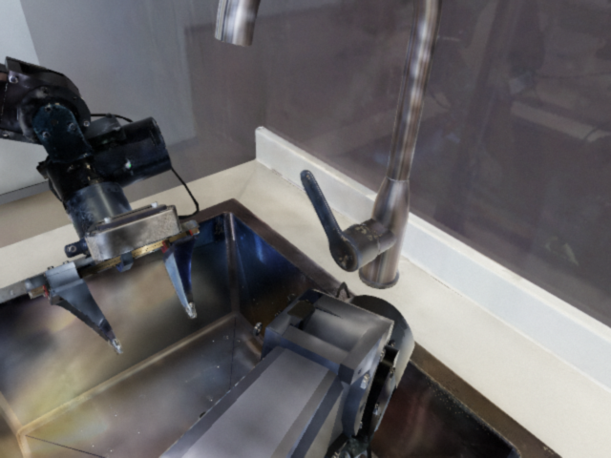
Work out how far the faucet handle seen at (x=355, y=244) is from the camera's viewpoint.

451 millimeters

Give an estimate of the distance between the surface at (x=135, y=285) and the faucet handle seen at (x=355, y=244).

317 millimeters

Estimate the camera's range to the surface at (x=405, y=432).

502 millimeters

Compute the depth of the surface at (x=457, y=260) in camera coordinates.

514 millimeters

